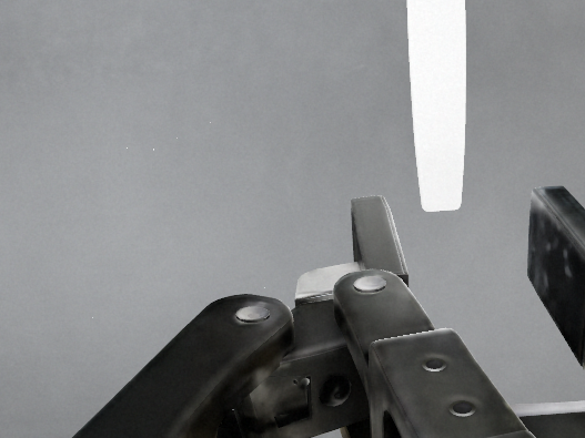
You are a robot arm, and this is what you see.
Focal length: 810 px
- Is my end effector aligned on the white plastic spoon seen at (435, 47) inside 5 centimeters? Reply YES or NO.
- YES
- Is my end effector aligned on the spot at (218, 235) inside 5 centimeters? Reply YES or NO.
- NO
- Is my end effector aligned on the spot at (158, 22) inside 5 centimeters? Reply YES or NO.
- NO
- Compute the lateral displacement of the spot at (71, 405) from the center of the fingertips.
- About 12.9 centimeters left, I think.
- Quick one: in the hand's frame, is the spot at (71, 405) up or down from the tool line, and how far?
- For the arm to point straight at the spot at (71, 405), its up/down shift in the gripper's own frame is 13.1 centimeters down.
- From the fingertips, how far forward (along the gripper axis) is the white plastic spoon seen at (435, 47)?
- Something like 2.8 centimeters.
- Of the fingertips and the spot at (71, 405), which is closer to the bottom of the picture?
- The spot at (71, 405) is nearer the bottom of the picture than the fingertips.
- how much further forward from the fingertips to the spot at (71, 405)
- It's 13.1 centimeters.
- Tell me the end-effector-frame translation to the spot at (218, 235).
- Go 6.5 centimeters left, 6.1 centimeters down and 14.3 centimeters forward.
